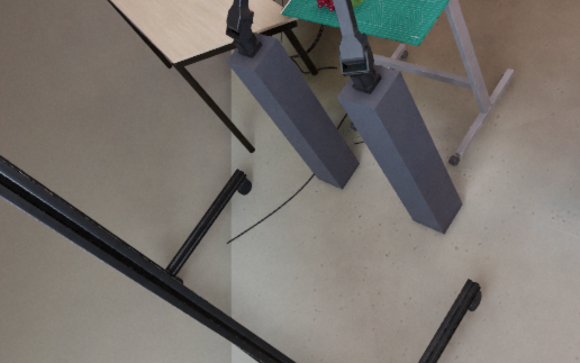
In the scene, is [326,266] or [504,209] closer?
[504,209]

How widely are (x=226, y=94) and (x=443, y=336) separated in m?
1.801

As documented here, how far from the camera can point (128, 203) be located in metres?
3.290

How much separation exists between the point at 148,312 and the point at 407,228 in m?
1.215

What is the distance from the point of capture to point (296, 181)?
2888mm

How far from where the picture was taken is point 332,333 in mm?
2440

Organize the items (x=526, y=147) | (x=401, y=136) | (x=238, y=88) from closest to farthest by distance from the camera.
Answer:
(x=401, y=136)
(x=526, y=147)
(x=238, y=88)

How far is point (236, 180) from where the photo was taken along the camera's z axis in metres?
2.869

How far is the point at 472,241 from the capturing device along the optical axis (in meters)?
2.387

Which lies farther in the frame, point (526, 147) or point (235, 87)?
point (235, 87)

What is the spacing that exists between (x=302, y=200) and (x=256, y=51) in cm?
85.1

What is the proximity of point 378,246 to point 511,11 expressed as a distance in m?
1.222

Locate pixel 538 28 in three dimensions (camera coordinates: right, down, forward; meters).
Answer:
(1.050, -0.646, 2.742)

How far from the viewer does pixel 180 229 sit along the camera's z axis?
3043 mm

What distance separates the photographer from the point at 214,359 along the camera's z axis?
260.4 centimetres

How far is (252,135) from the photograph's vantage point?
3.153 metres

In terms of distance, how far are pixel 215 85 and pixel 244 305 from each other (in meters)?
1.320

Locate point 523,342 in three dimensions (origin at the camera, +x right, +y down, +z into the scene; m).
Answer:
(0.765, 0.528, 2.135)

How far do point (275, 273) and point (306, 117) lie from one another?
692 millimetres

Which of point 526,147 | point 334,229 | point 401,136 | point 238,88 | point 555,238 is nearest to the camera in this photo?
point 401,136

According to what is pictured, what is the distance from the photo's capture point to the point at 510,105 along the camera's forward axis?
2.611 m

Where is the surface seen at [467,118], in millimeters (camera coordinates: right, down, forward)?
(729, -260, 2668)

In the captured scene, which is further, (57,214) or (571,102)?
(571,102)
